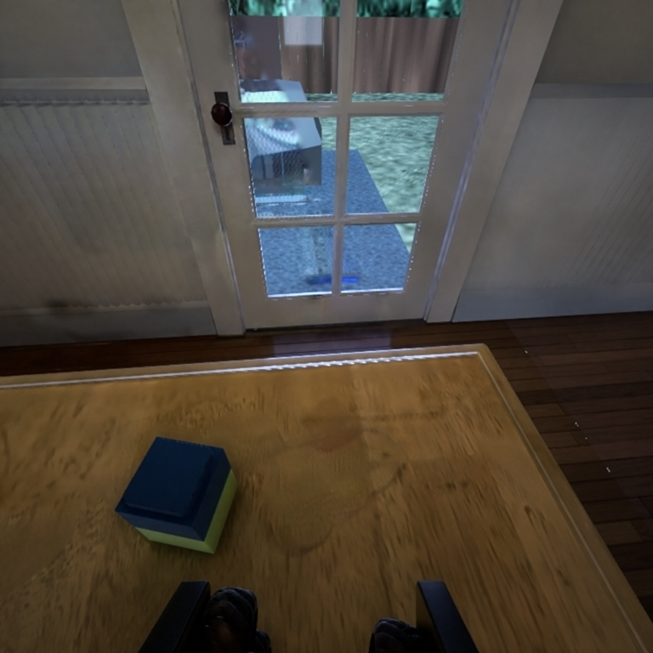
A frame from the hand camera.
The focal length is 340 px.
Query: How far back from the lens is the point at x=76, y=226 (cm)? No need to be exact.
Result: Close to 115 cm.
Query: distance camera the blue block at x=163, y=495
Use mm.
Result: Around 133 mm.
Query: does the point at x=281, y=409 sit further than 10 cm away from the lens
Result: Yes
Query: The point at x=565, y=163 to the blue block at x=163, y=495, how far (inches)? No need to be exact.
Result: They're about 58 in apart.
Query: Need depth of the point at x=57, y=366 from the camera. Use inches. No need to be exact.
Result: Roughly 56 in.
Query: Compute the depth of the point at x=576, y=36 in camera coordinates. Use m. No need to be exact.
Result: Approximately 0.93 m.
